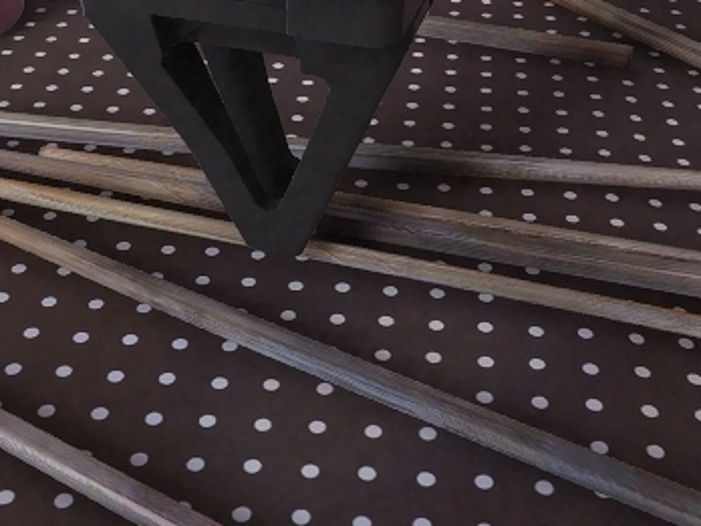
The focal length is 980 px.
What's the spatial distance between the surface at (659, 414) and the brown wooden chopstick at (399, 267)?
72mm

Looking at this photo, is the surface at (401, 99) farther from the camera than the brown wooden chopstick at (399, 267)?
Yes

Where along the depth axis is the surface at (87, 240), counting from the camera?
263mm

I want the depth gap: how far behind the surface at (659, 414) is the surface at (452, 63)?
131mm

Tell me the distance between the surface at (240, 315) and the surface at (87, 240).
57mm

